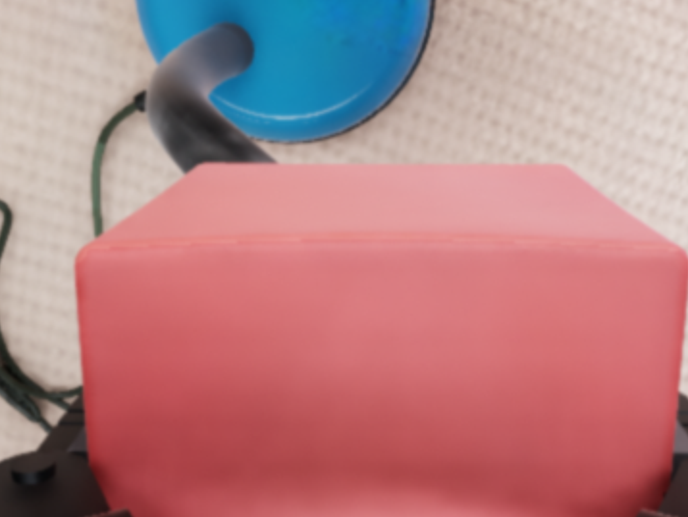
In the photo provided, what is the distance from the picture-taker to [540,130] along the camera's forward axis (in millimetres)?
480

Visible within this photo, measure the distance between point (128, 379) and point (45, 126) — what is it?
40.8 centimetres

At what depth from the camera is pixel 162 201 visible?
0.14m

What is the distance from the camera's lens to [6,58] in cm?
48.1

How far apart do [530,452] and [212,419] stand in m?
0.04

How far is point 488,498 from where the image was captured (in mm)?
112

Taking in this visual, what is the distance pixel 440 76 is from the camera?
0.47 metres

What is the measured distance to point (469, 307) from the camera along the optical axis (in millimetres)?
107

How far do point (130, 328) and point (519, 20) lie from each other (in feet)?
1.29

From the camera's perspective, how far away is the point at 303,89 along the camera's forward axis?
45.2 cm

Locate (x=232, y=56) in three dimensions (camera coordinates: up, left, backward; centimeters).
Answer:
(8.6, 4.8, -41.0)

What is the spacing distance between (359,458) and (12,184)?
1.405 feet

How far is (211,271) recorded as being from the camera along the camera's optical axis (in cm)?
10.7

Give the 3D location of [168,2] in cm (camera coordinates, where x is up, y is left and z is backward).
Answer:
(11.8, 8.0, -44.3)

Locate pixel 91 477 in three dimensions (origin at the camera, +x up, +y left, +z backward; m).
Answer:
(-0.025, 0.029, -0.108)

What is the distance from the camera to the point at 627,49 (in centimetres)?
46.7
